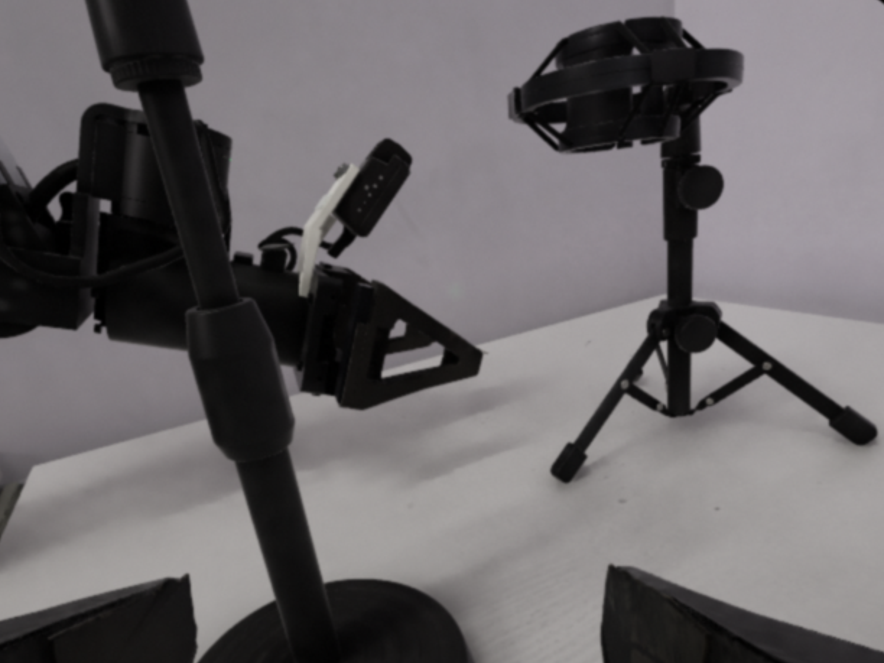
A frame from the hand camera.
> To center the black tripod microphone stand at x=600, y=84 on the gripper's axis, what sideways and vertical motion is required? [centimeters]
6.6 right and 11.5 up
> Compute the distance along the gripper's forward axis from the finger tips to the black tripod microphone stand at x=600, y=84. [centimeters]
15.7
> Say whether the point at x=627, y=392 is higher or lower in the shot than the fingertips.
higher
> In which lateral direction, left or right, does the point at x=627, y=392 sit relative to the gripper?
right
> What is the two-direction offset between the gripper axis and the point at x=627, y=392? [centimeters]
12.2 right and 2.6 down
